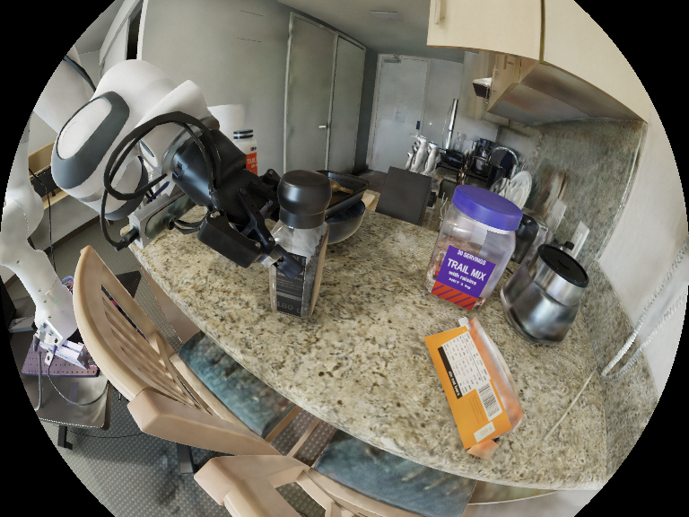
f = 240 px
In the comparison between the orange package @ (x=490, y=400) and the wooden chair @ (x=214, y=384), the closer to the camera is the orange package.
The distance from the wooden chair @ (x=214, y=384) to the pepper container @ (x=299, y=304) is 46.8 cm.
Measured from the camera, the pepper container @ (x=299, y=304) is 27.7 cm away.
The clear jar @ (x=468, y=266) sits 31.2 cm from the camera.
